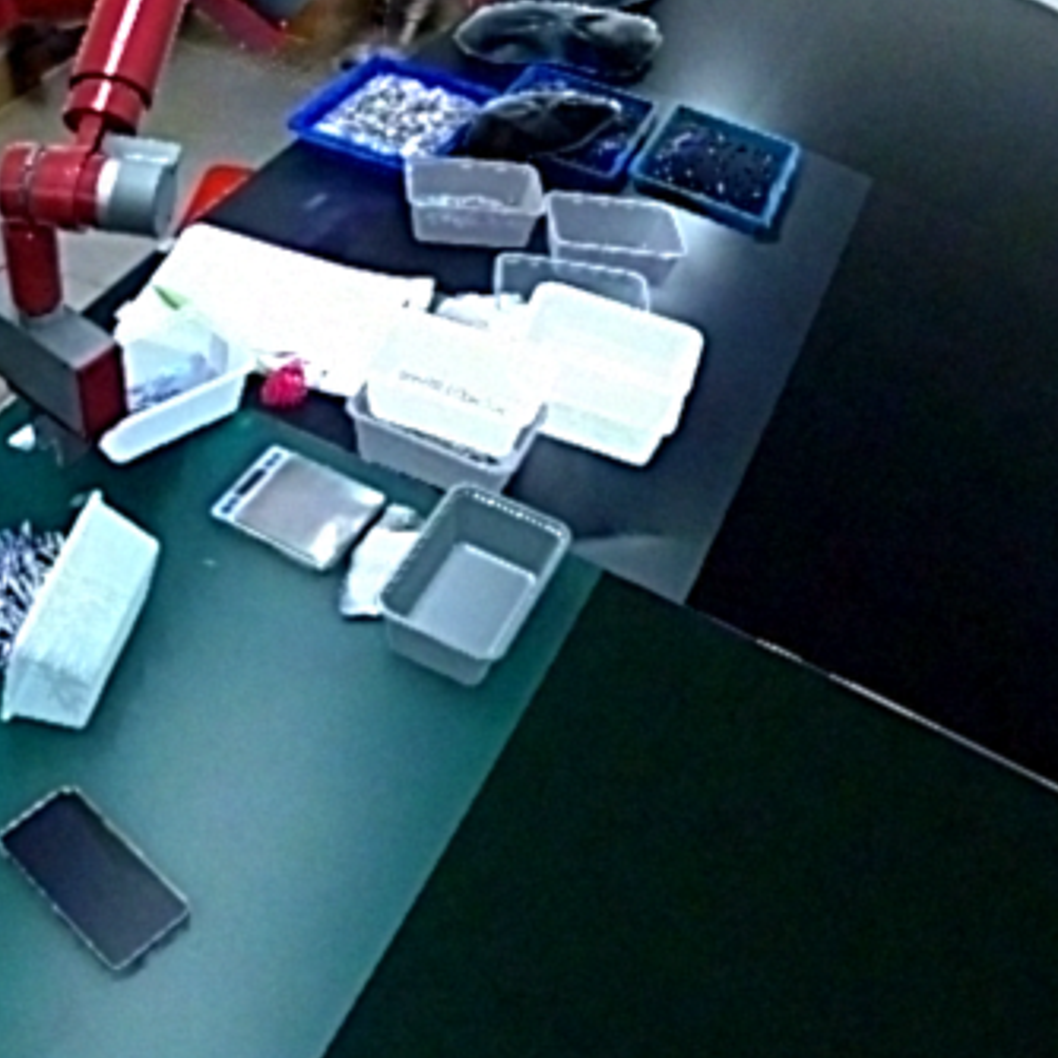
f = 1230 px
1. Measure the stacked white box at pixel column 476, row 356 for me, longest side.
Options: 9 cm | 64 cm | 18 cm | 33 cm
18 cm
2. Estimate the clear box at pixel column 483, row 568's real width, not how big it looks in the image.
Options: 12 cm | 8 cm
12 cm
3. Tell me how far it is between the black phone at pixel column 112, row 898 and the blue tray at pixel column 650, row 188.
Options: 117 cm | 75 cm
117 cm
